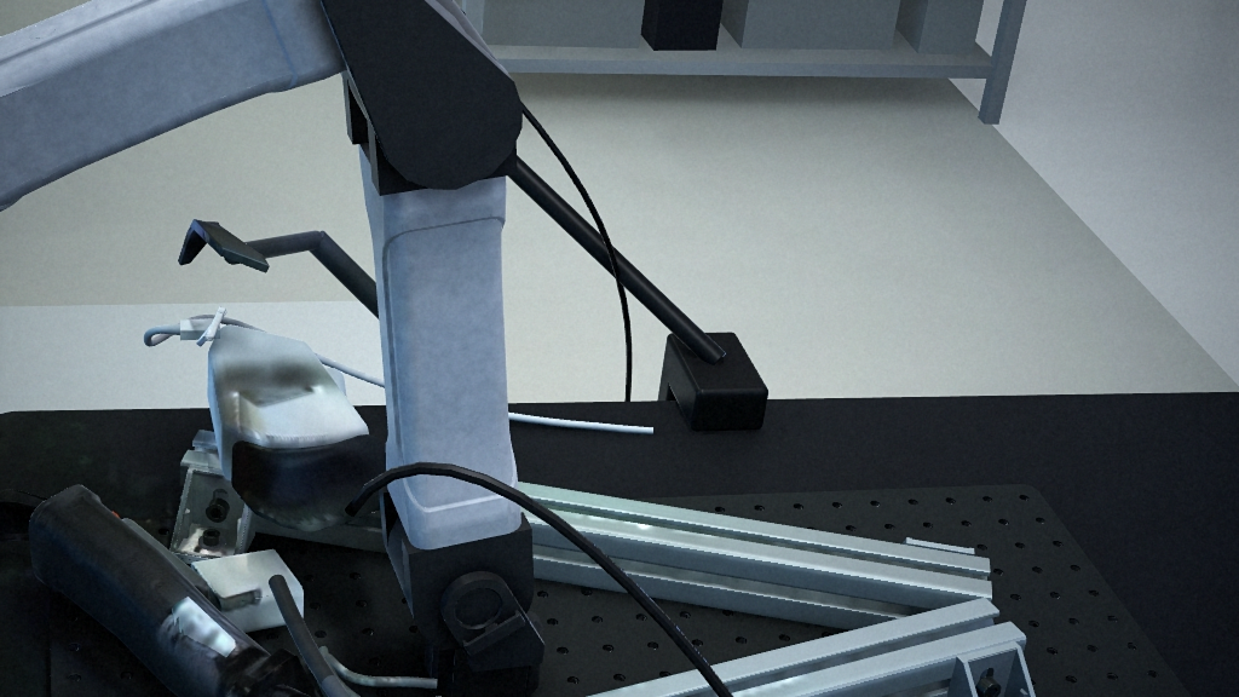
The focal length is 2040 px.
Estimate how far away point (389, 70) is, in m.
0.841
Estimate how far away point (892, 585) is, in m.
1.125
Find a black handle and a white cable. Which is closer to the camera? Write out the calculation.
Black handle: at (191, 629), depth ≈ 99.8 cm
White cable: at (608, 427), depth ≈ 132.5 cm
Depths: 99.8 < 132.5
Closer to the camera: black handle
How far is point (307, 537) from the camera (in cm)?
115.4
